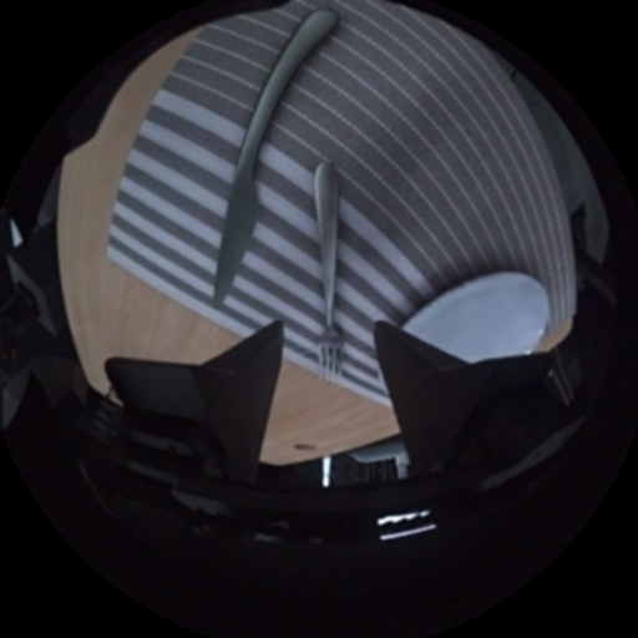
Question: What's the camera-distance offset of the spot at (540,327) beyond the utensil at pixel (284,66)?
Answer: 0.106 m

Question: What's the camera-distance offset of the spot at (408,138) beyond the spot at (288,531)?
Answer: 0.058 m

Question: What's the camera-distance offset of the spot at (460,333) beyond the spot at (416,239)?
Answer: 0.054 m

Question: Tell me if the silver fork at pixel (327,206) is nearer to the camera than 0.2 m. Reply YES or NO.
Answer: YES

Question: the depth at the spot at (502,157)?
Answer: 0.091 m

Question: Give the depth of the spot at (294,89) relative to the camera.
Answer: 0.080 m

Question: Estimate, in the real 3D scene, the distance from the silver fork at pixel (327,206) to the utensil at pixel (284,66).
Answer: 0.088 m

